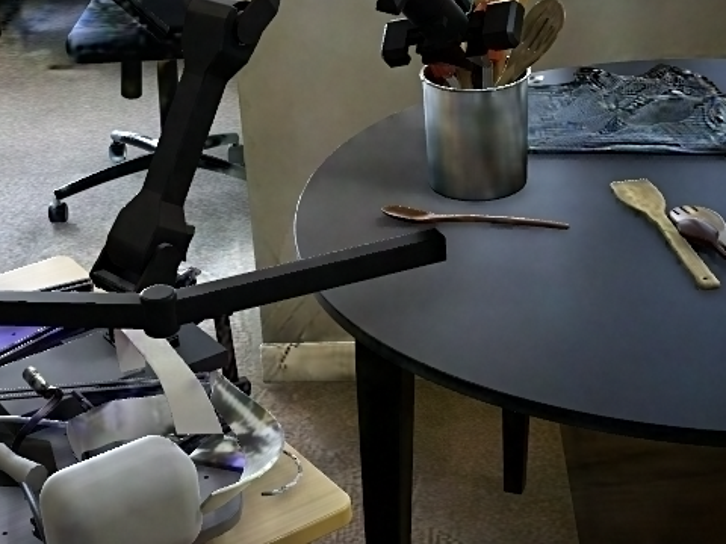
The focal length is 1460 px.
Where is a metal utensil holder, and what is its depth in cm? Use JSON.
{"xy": [495, 145], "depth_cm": 187.9}
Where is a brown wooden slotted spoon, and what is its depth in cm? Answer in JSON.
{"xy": [518, 58], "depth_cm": 184.4}
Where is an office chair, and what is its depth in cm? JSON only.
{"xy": [139, 11], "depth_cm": 331.6}
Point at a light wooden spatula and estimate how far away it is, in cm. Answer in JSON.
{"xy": [626, 194], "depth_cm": 188.6}
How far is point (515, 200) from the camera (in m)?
1.91
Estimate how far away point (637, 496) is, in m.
2.55
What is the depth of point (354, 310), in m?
1.69
